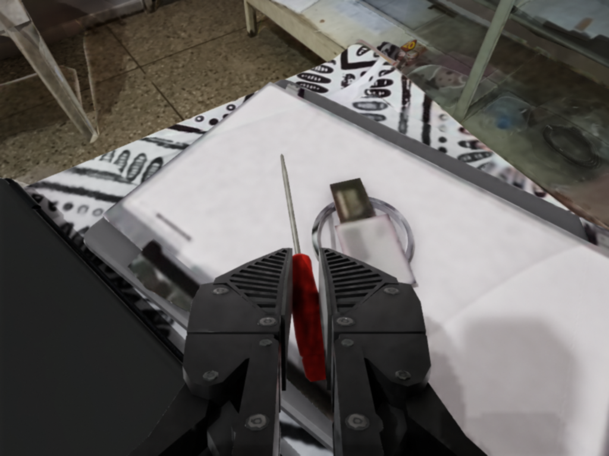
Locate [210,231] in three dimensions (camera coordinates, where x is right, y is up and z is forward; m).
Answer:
(-0.063, -0.003, 0.263)

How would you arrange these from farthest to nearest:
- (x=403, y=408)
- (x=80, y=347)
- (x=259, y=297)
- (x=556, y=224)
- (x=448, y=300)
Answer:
(x=556, y=224) > (x=448, y=300) > (x=80, y=347) > (x=259, y=297) > (x=403, y=408)

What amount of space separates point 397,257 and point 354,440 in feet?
0.598

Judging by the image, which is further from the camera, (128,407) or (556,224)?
(556,224)

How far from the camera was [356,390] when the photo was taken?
0.253 feet

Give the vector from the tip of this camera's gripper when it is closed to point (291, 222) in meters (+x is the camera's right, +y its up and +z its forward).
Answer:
(-0.007, 0.025, 0.016)

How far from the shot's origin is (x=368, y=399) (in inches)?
2.92

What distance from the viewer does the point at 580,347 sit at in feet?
0.717

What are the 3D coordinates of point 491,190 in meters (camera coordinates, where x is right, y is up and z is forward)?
(0.136, 0.027, 0.286)

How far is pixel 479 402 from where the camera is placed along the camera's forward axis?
203mm

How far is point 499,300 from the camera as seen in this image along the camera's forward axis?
23.5 centimetres

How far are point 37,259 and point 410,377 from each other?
0.245 meters

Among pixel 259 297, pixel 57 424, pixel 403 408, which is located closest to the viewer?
pixel 403 408

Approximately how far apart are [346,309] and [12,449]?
18.0cm

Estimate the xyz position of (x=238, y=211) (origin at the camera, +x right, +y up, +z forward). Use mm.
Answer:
(-45, 12, 272)

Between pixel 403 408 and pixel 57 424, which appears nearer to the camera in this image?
pixel 403 408

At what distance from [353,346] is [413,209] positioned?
0.637 feet

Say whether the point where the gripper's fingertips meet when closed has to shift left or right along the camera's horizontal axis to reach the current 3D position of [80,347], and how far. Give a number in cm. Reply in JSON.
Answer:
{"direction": "left", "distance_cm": 12.0}

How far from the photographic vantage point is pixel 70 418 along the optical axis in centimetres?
19.0

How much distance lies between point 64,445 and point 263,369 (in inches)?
6.32

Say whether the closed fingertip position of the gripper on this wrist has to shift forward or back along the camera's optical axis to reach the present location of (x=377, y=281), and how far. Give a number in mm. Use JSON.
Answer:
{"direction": "back", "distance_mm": 38}

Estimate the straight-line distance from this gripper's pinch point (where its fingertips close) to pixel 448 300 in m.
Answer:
0.106

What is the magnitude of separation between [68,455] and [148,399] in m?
0.040

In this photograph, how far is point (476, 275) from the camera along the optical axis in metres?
0.244

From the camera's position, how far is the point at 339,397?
75 mm

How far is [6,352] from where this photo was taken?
0.208 m

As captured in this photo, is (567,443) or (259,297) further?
(567,443)
